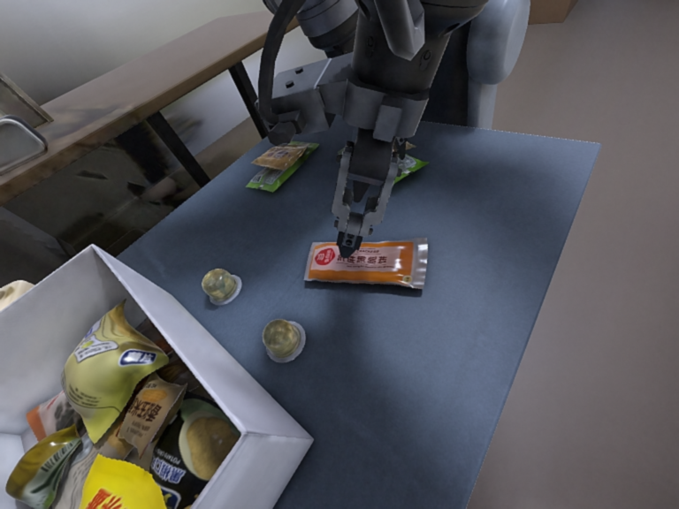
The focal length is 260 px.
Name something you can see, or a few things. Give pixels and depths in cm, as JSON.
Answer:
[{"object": "jelly cup", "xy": [278, 340], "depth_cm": 26.8}, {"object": "golden brown cracker pack", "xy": [279, 161], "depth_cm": 47.7}, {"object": "orange snack pack", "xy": [398, 269], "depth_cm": 30.6}, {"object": "pale yellow chips bag", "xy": [112, 342], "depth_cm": 25.9}, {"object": "olive yellow small bag", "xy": [33, 485], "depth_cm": 23.0}]

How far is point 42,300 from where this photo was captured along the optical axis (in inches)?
10.74

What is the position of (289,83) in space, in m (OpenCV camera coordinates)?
(-0.031, -0.105, 0.160)

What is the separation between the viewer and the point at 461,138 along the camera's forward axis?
45.0 centimetres

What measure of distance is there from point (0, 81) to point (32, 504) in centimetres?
91.8

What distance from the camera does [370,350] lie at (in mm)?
274

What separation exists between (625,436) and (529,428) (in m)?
0.19

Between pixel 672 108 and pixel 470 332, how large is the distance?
1796 millimetres

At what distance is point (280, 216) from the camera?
43.3 cm

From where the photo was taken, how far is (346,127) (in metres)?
0.56

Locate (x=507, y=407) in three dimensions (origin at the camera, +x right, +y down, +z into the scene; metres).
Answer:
(0.437, 0.398, 0.679)

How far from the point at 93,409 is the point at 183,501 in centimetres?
12.3

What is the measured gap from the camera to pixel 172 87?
25.59 inches

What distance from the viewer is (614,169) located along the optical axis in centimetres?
104.9

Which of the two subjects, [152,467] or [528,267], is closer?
[152,467]

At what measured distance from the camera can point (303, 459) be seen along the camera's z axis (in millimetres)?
232

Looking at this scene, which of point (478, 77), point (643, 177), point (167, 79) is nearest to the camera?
point (478, 77)

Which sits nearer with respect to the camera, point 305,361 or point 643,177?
point 305,361
